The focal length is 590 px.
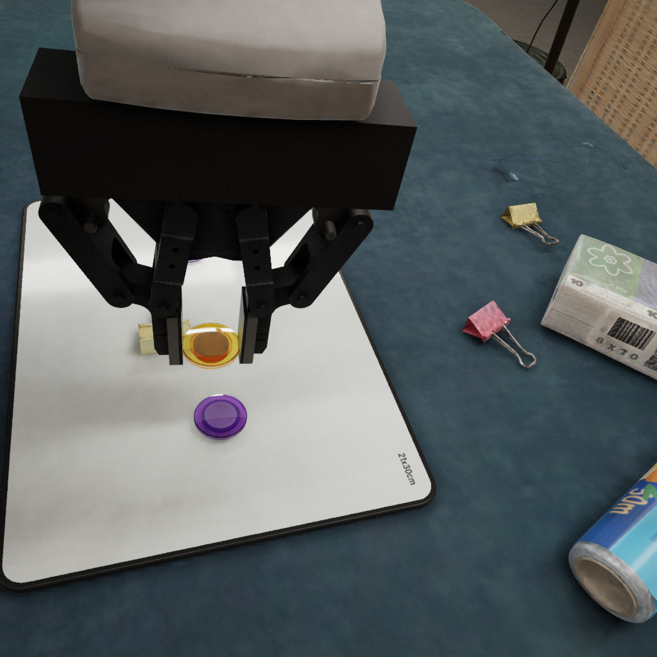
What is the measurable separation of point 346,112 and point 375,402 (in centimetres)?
25.9

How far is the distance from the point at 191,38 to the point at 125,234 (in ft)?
1.152

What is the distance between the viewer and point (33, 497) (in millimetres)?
295

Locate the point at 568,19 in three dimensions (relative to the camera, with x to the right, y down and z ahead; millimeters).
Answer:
(450, -580, 1107)

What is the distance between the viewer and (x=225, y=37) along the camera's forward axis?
11.5 centimetres

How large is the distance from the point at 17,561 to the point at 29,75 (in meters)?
0.230

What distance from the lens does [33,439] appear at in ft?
1.038

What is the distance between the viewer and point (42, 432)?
1.050 feet

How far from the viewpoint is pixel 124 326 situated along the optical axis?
380 millimetres

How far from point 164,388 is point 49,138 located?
23.5 cm

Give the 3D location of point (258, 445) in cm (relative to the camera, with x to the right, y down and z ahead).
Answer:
(-4.0, 6.7, 33.6)

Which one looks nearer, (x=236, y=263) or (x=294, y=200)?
(x=294, y=200)

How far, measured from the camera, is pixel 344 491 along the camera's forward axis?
1.066 feet

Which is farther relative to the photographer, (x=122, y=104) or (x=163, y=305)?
(x=163, y=305)

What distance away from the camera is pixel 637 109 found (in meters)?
1.271

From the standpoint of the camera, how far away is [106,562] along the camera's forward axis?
27.9 cm

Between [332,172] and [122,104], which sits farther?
[332,172]

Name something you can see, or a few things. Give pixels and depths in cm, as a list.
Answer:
- yellow binder clip (521, 213): 54.1 cm
- pink binder clip (489, 317): 43.2 cm
- orange disc (219, 350): 30.5 cm
- purple disc (228, 419): 33.7 cm
